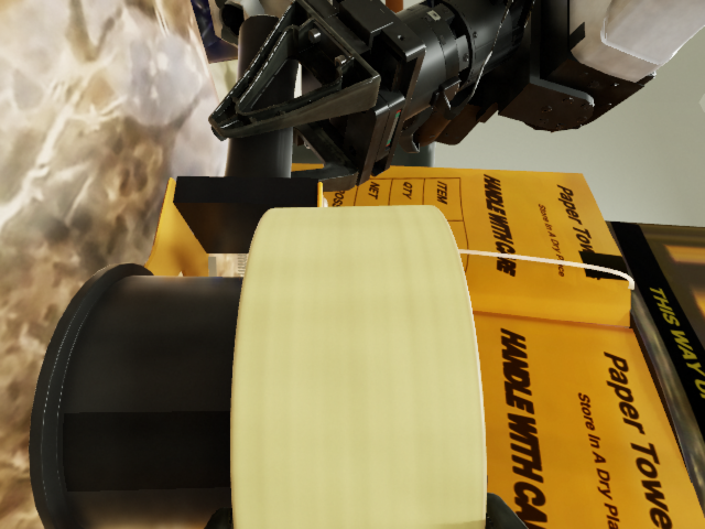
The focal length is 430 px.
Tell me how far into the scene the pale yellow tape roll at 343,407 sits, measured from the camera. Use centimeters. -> 8.1 centimeters
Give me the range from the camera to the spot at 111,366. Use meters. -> 0.102 meters
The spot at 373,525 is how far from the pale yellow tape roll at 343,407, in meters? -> 0.023 meters
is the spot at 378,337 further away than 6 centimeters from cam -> yes
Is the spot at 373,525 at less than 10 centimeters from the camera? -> yes
